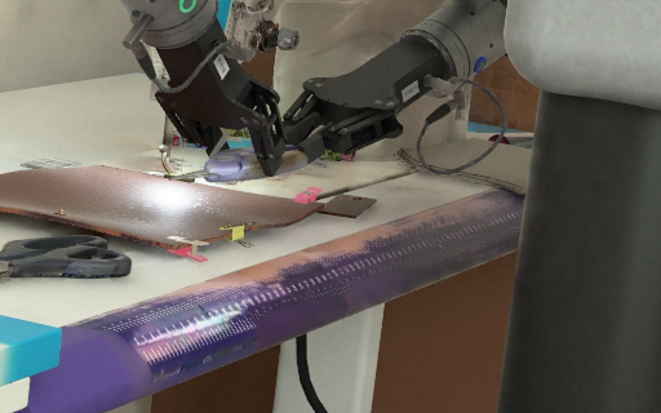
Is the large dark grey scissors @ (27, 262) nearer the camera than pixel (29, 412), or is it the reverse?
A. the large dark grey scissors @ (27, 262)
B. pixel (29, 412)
B
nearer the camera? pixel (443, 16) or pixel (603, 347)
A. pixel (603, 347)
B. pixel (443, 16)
A
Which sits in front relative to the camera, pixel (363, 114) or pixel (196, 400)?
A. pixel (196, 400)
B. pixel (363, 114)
B
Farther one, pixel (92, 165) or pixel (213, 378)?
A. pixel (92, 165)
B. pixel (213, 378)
B
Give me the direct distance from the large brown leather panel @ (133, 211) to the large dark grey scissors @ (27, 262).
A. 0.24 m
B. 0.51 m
A
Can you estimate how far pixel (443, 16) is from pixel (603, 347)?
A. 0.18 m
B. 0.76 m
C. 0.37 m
C
